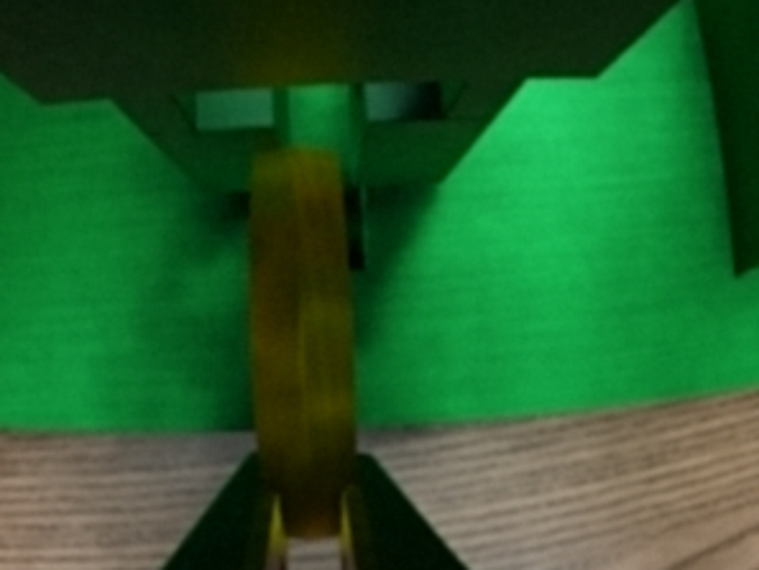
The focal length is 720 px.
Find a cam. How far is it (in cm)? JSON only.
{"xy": [302, 333], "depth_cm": 6.9}
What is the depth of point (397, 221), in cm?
12.7
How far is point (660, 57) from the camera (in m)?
0.13
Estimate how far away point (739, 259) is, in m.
0.12
